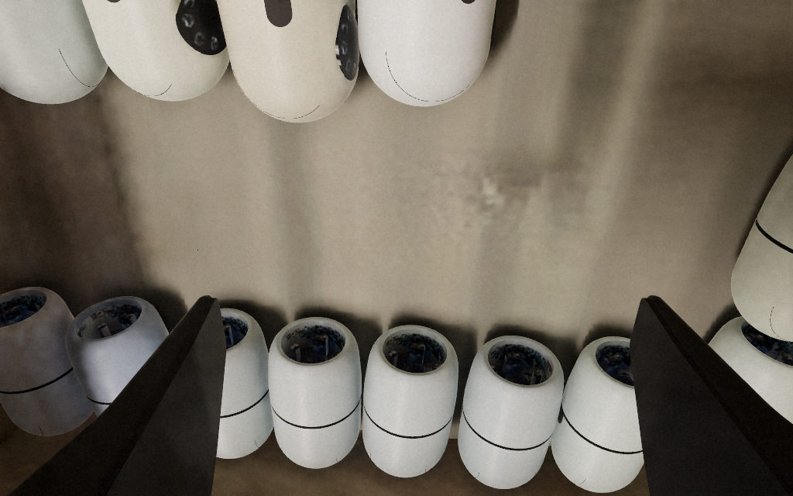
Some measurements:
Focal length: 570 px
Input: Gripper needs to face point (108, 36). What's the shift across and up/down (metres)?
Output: left by 0.144, then up by 0.016
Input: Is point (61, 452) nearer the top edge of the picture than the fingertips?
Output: no
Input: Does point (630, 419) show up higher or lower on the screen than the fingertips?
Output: lower
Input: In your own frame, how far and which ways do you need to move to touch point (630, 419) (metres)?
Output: right by 0.147, then down by 0.219, then forward by 0.184
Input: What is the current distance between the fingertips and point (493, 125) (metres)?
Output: 0.264
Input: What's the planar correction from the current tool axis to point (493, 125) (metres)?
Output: right by 0.053, then down by 0.045
